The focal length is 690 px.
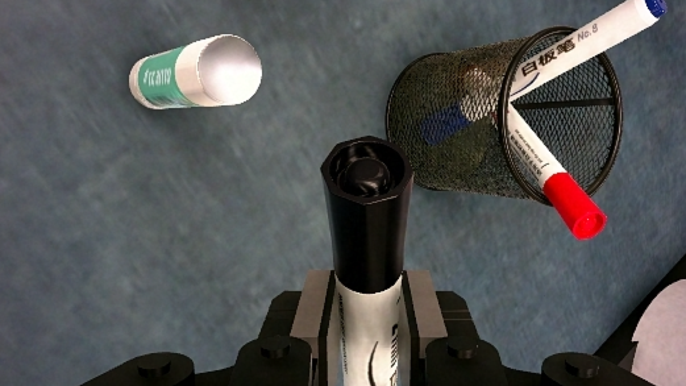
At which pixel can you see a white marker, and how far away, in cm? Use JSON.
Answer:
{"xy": [590, 37], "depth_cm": 32.1}

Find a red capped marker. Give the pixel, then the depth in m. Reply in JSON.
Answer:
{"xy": [531, 156], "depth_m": 0.341}

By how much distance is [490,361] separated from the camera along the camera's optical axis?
11.0 cm

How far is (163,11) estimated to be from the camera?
327mm

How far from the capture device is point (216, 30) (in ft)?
1.12

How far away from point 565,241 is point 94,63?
13.13 inches

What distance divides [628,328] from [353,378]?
1.348 feet

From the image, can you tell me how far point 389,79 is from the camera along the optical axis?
39.7cm

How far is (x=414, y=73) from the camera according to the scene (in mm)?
390

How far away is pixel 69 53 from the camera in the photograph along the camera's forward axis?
12.07 inches

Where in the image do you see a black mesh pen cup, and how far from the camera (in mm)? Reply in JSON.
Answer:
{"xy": [399, 124], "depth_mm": 386}

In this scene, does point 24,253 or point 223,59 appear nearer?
point 223,59

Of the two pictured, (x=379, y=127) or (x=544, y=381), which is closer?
(x=544, y=381)

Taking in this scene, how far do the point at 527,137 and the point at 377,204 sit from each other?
0.820ft

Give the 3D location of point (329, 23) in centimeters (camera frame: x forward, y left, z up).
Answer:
(37.4, 0.7, 9.2)

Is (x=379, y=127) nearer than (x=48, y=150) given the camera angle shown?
No

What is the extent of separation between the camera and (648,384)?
0.10m

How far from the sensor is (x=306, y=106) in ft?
1.21

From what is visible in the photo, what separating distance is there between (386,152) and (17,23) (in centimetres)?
23.1

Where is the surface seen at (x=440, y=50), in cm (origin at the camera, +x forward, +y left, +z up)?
(41.5, -5.9, 8.6)
